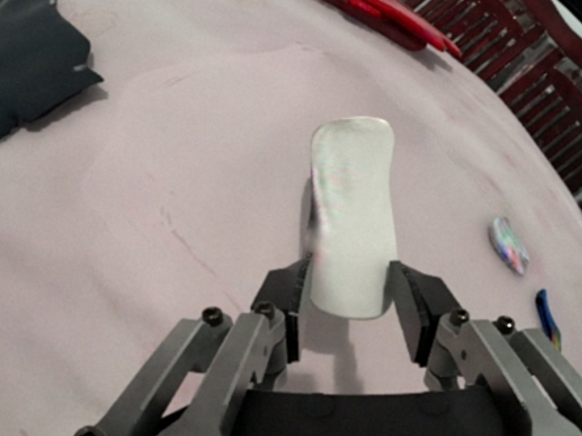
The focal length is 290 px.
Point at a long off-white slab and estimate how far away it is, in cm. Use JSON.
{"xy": [340, 261], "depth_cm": 13.4}
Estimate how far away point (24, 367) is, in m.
0.108
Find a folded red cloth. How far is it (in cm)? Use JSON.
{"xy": [375, 13], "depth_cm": 45.3}
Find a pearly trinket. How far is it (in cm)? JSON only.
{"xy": [500, 231], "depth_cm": 34.0}
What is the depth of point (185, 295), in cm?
18.1
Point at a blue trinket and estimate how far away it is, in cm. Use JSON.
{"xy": [553, 335], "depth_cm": 33.5}
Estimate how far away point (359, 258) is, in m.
0.136
